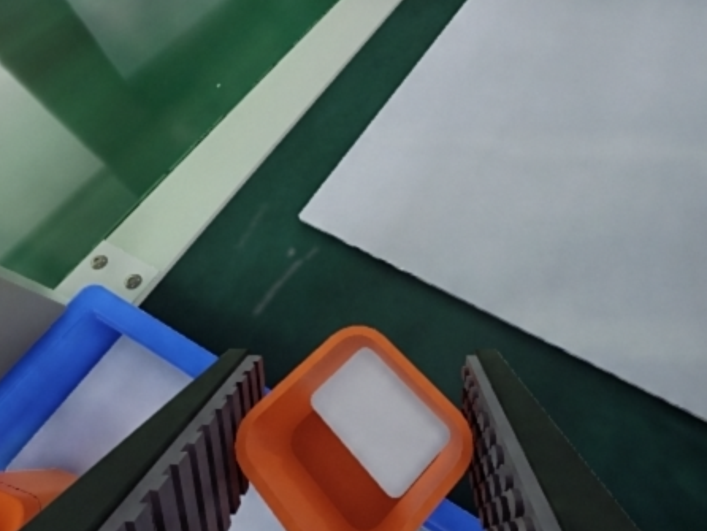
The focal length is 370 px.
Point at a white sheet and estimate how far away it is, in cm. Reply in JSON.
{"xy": [679, 208], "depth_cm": 20.6}
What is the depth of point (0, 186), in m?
0.22
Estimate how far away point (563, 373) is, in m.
0.17
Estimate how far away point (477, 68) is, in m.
0.25
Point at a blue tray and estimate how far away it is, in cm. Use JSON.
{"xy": [78, 347], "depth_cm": 15.6}
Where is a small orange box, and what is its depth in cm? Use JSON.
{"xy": [347, 466], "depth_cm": 8.8}
